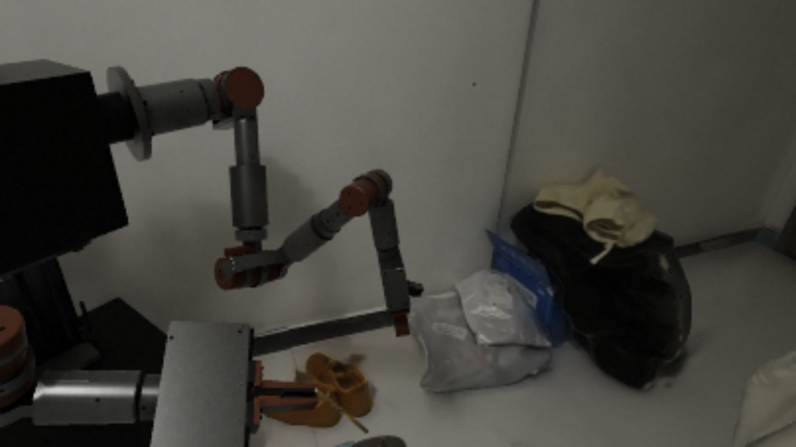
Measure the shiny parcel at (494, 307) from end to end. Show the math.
Actual size ≈ 28.6 cm
Endpoints: (475, 272), (515, 344)
Size in pixels = √((515 − 475)² + (344 − 272)²) = 82 px
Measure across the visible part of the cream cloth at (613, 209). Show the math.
Actual size ≈ 32.6 cm
Endpoints: (562, 185), (654, 229)
Size in pixels = √((654 − 562)² + (229 − 185)²) = 102 px
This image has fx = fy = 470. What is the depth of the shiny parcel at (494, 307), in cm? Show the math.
Depth = focal length × actual size ÷ size in pixels = 470 × 28.6 ÷ 82 = 163.9 cm
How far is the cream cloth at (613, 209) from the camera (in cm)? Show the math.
Depth = focal length × actual size ÷ size in pixels = 470 × 32.6 ÷ 102 = 150.2 cm
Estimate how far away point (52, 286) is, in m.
1.062
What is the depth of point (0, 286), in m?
1.002
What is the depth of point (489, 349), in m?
1.487
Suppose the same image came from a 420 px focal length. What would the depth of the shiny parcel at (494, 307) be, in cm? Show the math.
Depth = focal length × actual size ÷ size in pixels = 420 × 28.6 ÷ 82 = 146.5 cm
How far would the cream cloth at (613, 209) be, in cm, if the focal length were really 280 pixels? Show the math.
Depth = focal length × actual size ÷ size in pixels = 280 × 32.6 ÷ 102 = 89.5 cm
